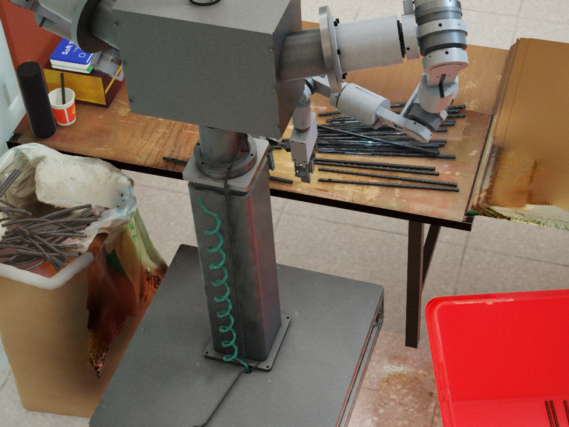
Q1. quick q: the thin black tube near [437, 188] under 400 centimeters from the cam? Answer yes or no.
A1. yes

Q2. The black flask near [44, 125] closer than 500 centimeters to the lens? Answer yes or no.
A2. yes

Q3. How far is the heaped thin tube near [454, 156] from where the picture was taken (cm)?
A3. 309 centimeters

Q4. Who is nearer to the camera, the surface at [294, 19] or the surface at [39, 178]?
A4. the surface at [294, 19]

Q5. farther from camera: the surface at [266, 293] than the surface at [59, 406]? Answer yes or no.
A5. no

